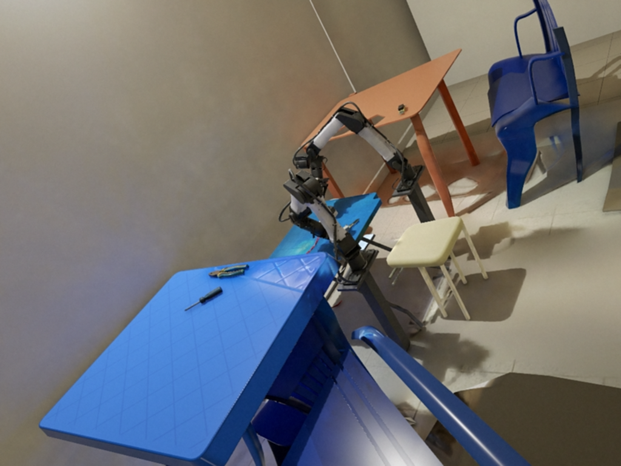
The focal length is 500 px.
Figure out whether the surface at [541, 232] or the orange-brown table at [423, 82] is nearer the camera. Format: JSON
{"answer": "surface at [541, 232]"}
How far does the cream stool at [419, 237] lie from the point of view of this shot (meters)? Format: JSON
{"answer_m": 2.17}
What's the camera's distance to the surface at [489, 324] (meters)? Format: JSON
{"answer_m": 2.06}
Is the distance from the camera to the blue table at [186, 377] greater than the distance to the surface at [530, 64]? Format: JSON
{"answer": false}
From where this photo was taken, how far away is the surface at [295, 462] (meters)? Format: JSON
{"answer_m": 1.30}
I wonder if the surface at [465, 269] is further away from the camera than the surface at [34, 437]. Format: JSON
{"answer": true}
